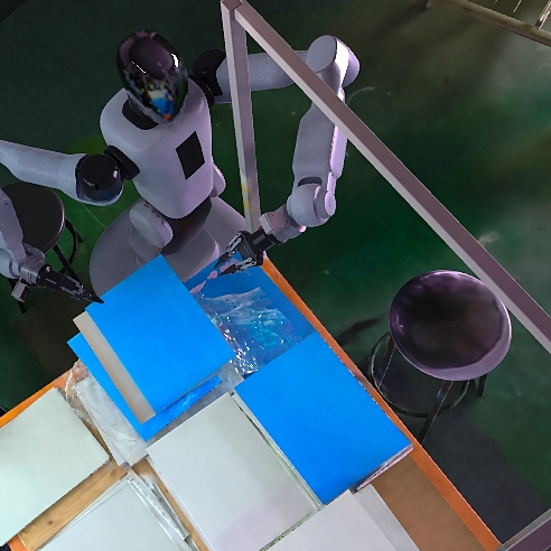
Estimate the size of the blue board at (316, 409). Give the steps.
True size ≈ 35.4 cm
Edge pixels: (276, 357), (367, 474)
Size in the image = sqrt((367 - 276)^2 + (474 - 357)^2) = 148 px
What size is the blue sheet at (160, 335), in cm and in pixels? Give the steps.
True size ≈ 35.3 cm
Edge pixels: (121, 281), (196, 385)
Size in the image = sqrt((196 - 121)^2 + (385 - 281)^2) = 128 px
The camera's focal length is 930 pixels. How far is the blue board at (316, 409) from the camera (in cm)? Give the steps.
Depth = focal length * true size / size in the image = 930 * 35.4 / 148 = 222.4 cm
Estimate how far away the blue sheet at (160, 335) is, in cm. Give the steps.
Depth = focal length * true size / size in the image = 930 * 35.3 / 128 = 256.5 cm
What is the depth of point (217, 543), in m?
2.18
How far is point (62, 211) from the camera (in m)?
3.09
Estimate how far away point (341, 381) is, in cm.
226.5
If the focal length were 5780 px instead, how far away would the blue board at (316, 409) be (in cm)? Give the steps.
Depth = focal length * true size / size in the image = 5780 * 35.4 / 148 = 1382.5 cm
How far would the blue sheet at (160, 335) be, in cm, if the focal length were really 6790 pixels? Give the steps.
Depth = focal length * true size / size in the image = 6790 * 35.3 / 128 = 1872.6 cm
